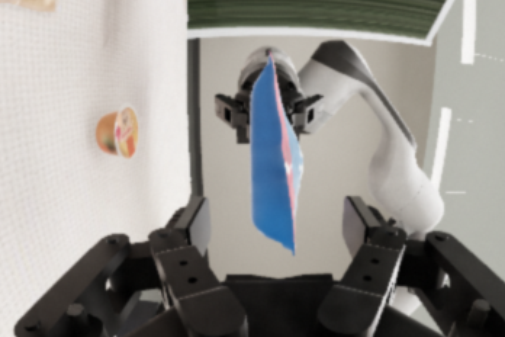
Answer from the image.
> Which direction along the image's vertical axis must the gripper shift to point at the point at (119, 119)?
up
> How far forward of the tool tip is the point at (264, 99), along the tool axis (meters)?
0.030
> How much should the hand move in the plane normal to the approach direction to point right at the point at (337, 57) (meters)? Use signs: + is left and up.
[-0.099, +0.101]
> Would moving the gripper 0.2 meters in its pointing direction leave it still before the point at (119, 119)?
yes
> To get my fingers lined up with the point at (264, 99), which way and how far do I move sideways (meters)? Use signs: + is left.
+0.006
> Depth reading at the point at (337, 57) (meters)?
0.478
